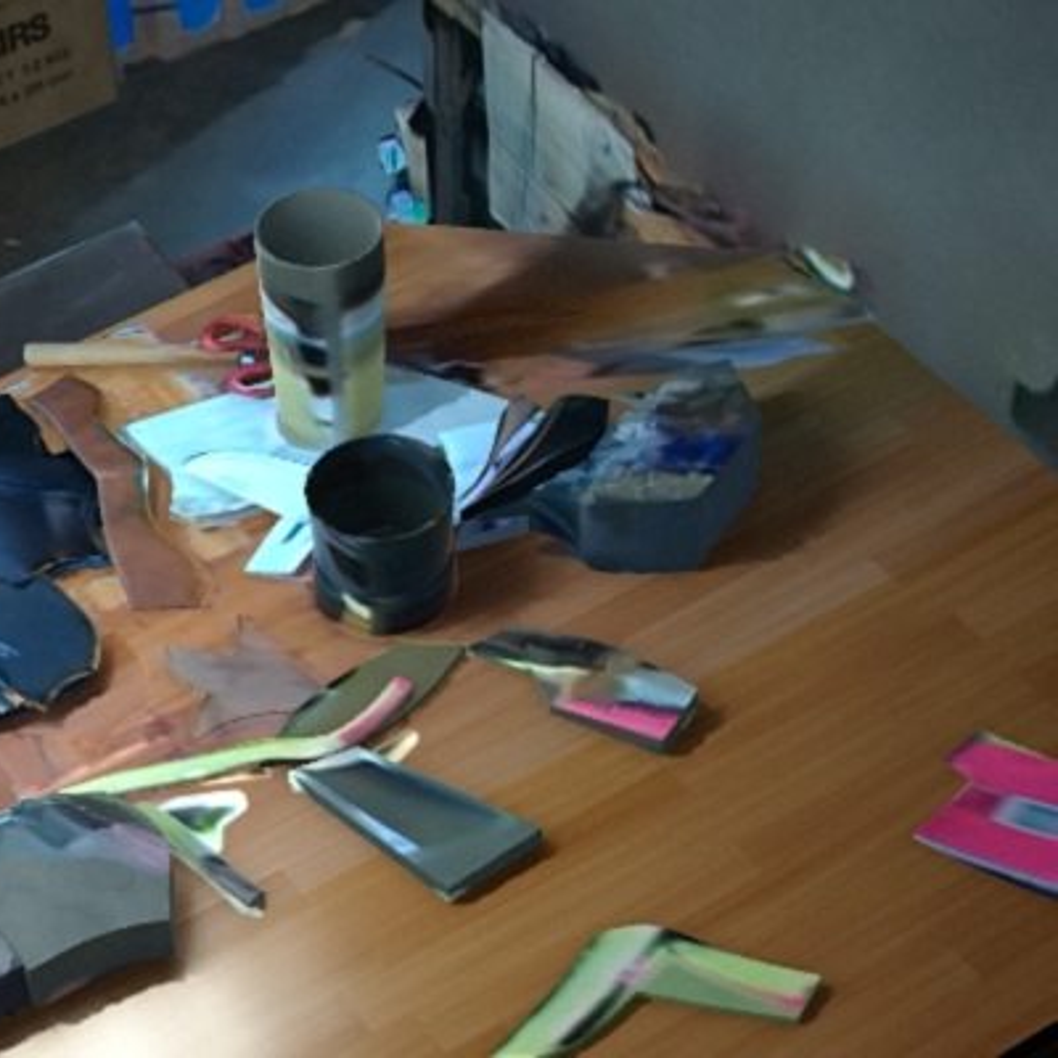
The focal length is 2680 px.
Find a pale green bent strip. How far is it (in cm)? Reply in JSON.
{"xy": [651, 974], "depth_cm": 218.4}
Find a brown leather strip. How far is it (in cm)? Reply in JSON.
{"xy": [91, 440], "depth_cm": 264.7}
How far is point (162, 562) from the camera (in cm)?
254.8
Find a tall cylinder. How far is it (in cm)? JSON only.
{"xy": [326, 231], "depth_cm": 255.4}
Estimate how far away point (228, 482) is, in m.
2.602
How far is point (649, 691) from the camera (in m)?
2.363
